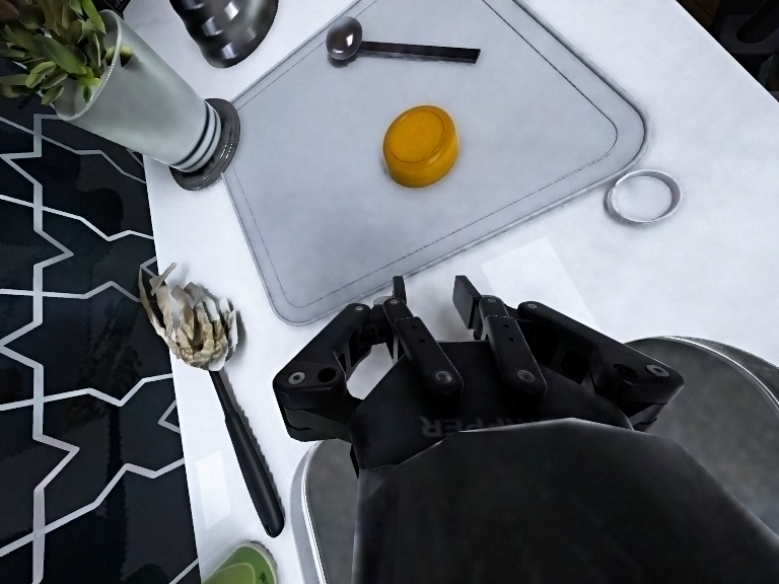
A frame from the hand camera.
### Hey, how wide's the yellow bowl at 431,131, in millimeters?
Probably around 72 mm.

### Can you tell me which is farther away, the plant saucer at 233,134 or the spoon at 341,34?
Probably the plant saucer.

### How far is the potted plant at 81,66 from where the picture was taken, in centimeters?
Maybe 21.1 cm.

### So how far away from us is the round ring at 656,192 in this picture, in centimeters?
Roughly 17.9 cm.

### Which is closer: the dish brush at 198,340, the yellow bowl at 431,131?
The yellow bowl, it seems.

